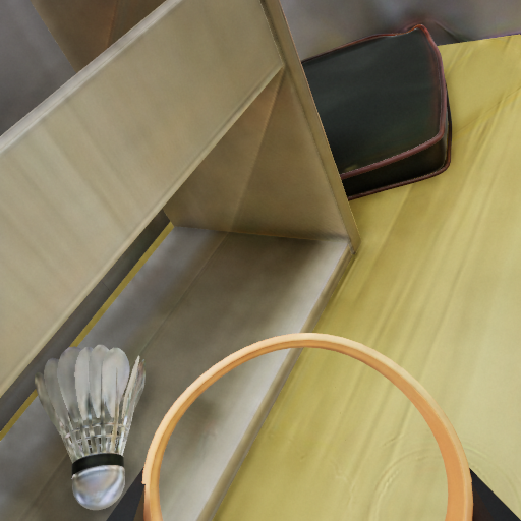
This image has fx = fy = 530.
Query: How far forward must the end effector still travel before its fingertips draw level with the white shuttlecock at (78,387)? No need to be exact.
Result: Looks like 14cm.
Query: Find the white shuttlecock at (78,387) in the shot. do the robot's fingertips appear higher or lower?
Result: The robot's fingertips are lower in the shot.
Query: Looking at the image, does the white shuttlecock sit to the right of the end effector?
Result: no
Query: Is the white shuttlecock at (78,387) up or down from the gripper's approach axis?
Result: Go down.
